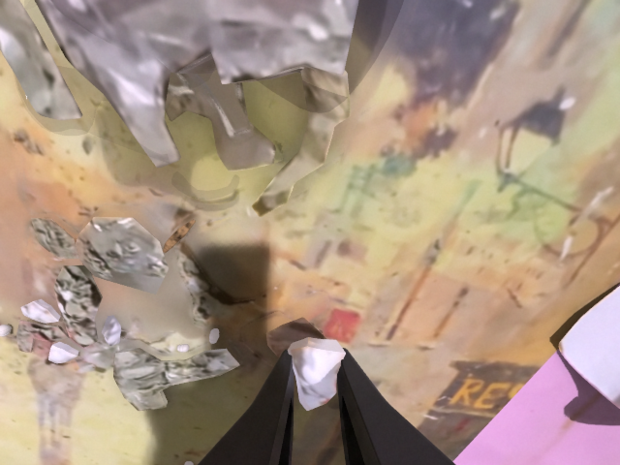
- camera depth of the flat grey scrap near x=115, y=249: 0.116 m
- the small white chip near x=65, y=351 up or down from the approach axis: down
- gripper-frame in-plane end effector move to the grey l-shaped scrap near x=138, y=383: 0.085 m to the left; 0.038 m down
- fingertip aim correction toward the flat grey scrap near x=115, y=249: 0.079 m to the left; 0.033 m up
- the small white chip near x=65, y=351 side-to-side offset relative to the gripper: 0.114 m to the left
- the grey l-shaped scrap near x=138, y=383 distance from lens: 0.142 m
